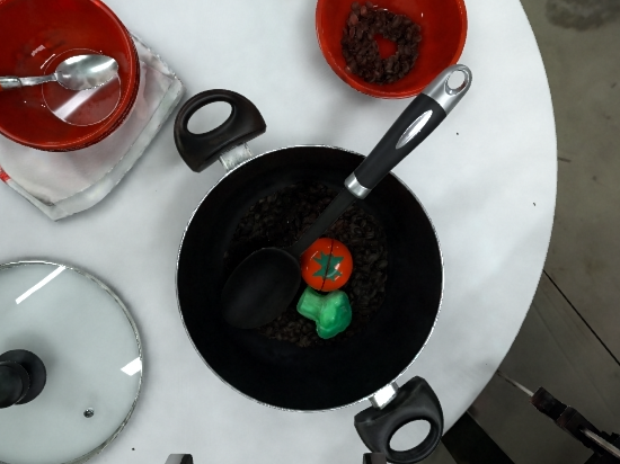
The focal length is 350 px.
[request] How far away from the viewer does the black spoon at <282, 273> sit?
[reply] 40.5 cm.
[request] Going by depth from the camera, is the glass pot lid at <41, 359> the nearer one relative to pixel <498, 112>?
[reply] Yes.
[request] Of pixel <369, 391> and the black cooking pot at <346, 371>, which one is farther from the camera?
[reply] The black cooking pot at <346, 371>.
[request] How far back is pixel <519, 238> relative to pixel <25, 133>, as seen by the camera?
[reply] 9.2 cm.
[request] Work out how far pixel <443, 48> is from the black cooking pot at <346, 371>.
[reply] 37.3 cm.
